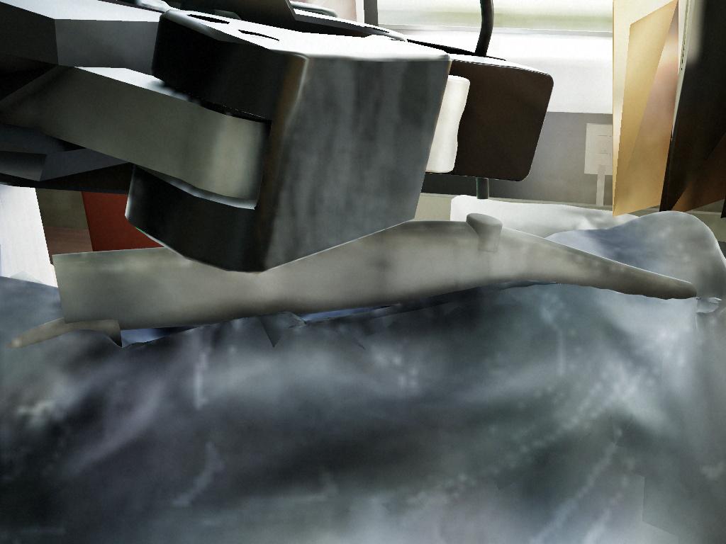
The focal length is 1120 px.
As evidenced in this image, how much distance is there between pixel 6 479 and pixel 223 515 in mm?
38

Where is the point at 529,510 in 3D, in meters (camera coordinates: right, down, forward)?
(0.031, 0.045, 0.209)

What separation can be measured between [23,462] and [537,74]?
0.386 ft

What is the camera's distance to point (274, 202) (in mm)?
128

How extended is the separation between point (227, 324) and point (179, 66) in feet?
0.301

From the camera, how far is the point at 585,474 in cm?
21.7

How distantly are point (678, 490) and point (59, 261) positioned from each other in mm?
133

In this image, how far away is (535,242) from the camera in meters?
0.228

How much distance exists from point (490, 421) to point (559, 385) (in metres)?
0.017

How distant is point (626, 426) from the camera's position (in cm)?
22.4

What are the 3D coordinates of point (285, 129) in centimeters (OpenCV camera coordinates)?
(-0.9, -1.6, 12.5)

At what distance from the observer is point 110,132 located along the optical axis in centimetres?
13.3

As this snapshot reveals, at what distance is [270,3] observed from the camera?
0.171m

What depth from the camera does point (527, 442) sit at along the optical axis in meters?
0.213

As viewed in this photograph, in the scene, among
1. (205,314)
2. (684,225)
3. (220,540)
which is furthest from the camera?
(684,225)

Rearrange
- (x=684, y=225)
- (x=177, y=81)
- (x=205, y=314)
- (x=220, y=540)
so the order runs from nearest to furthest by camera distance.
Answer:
(x=177, y=81) < (x=220, y=540) < (x=205, y=314) < (x=684, y=225)

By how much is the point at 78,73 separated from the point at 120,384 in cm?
8.5

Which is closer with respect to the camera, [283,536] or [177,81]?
[177,81]

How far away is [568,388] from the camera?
0.221 m

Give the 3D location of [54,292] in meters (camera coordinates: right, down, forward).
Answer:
(-0.063, 0.004, 0.228)

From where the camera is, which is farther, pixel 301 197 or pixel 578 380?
pixel 578 380

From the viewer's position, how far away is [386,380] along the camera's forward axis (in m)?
0.220
